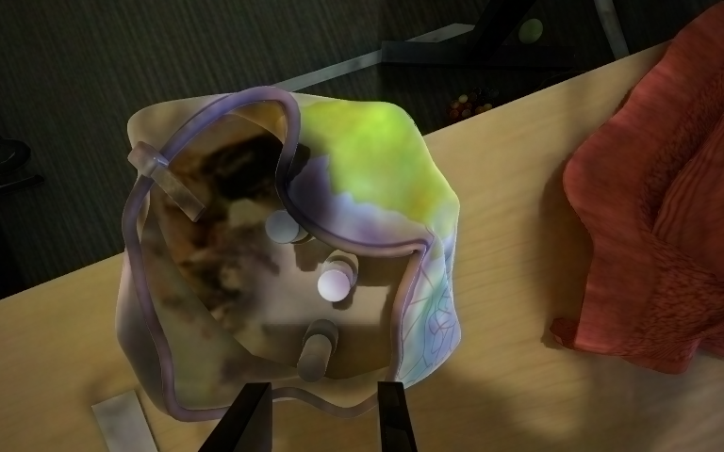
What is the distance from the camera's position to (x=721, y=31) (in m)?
0.20

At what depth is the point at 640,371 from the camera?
225 millimetres

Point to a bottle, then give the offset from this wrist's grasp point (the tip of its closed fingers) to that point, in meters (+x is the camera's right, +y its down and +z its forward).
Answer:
(320, 343), offset (-0.011, 0.007, 0.065)

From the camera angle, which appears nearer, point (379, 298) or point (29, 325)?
point (379, 298)

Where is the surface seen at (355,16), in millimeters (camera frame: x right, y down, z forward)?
(-21, -707, 942)

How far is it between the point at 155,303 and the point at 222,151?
0.334 ft

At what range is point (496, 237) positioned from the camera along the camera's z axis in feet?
0.73

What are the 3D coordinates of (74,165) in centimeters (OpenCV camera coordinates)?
(-98.4, -20.8, 95.7)

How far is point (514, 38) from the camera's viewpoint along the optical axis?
945 mm

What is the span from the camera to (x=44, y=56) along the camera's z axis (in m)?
0.94

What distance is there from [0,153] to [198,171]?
1.39 metres

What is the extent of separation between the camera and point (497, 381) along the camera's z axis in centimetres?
22.5

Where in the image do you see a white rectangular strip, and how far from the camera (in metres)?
(125, 421), 0.223 metres

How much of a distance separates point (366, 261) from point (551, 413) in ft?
0.67

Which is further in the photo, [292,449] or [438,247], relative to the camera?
[292,449]

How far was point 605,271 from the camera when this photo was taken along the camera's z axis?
179mm

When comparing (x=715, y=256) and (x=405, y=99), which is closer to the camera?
(x=715, y=256)

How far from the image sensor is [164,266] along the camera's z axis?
7.27 inches

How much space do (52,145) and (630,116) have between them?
1.47m
